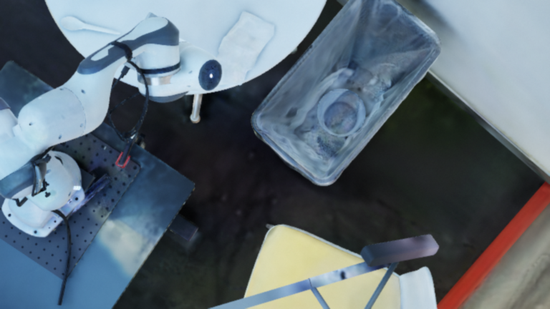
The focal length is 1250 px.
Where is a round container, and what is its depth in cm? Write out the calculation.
Location: (350, 114)
Edge pixels: (324, 95), (358, 130)
Size in the image = sqrt((358 - 324)**2 + (130 - 95)**2) = 49 px
Physical size ~ 14.9 cm
Depth = focal length * physical size / size in the image = 1250 * 14.9 / 49 = 380.1 cm
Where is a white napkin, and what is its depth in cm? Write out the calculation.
Location: (257, 33)
Edge pixels: (222, 40), (255, 61)
Size in the image = sqrt((255 - 222)**2 + (61 - 40)**2) = 39 px
Physical size ~ 9.9 cm
Depth = focal length * physical size / size in the image = 1250 * 9.9 / 39 = 317.3 cm
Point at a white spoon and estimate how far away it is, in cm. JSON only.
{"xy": [65, 21], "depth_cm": 312.8}
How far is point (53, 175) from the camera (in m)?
2.82
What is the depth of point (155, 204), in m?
3.25
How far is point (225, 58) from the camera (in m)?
3.11
